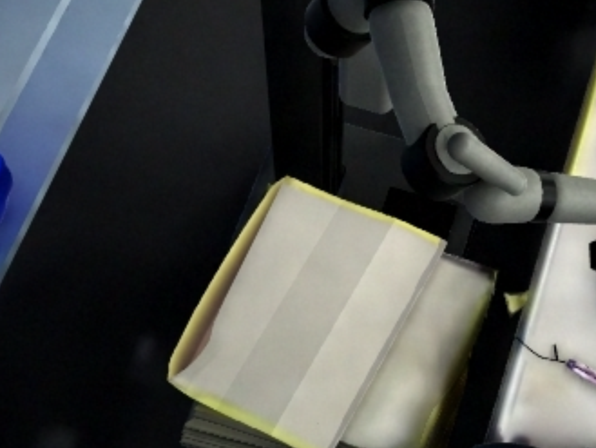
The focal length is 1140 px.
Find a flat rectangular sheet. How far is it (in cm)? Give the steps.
Position in the image: (294, 314)
Endpoints: (241, 422), (360, 205)
Size in the image = sqrt((360 - 241)^2 + (422 - 205)^2) = 247 px
Actual size: about 41.5 cm
Depth = focal length * actual size / size in the image = 1140 * 41.5 / 247 = 191.5 cm
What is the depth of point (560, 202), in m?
1.367
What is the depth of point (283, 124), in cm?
206.2
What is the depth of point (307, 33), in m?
1.565
